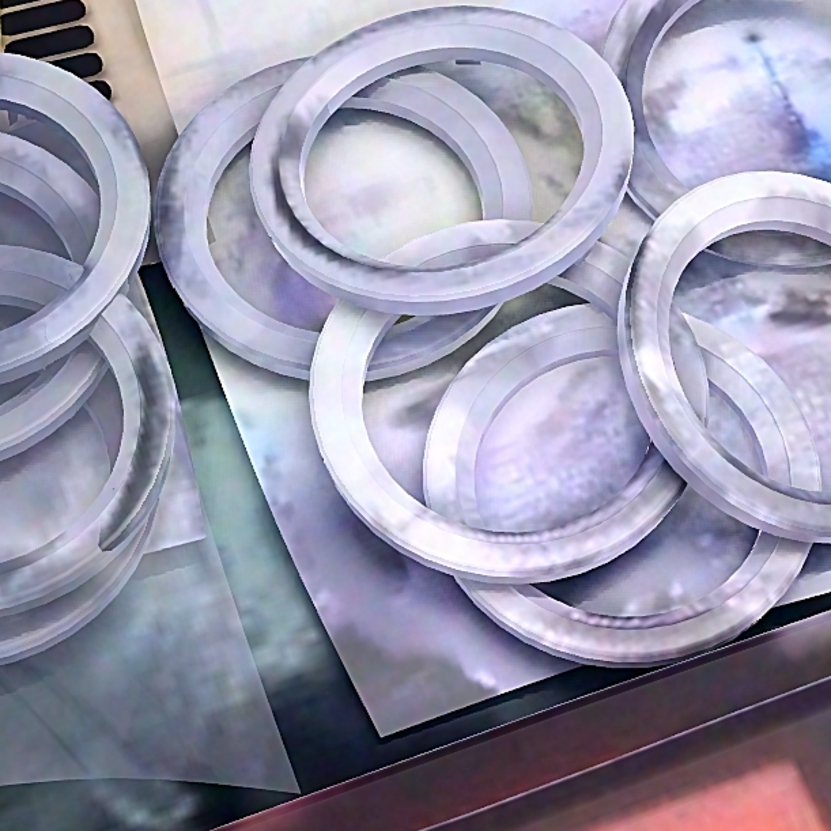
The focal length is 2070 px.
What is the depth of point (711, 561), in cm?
44.6
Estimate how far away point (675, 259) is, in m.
0.442
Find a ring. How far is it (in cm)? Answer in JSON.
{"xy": [393, 286], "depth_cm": 43.9}
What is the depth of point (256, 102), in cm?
47.9
